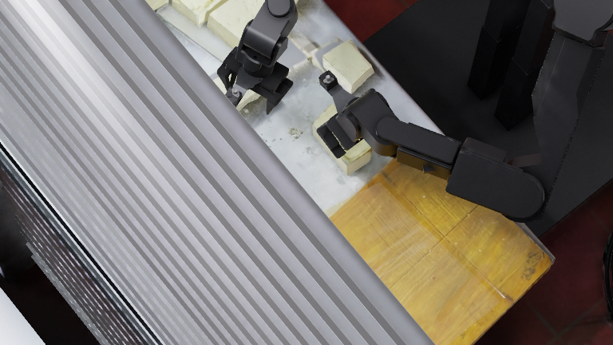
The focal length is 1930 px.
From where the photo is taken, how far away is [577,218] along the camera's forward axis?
4465mm

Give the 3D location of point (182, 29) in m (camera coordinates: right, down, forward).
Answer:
(-0.243, -0.279, 3.786)

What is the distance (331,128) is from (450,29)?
1.01m

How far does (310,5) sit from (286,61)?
0.412ft

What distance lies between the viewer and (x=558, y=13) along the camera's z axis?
10.698 feet

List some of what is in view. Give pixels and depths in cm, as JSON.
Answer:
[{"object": "pale yellow cheese block", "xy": [339, 58], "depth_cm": 372.2}]

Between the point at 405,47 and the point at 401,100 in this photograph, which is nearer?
the point at 401,100

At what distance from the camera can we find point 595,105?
4392 mm

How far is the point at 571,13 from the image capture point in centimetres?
324.9

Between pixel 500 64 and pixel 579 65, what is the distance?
3.124 ft

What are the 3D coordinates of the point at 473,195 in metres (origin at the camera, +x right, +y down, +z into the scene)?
(0.290, 0.040, 3.355)

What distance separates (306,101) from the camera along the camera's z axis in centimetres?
375.5

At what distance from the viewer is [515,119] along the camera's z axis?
4313mm

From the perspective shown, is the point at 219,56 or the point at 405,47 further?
the point at 405,47

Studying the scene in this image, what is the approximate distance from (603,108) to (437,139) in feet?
3.62

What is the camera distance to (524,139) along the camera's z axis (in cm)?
436.4

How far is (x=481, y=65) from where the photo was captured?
4.23 meters
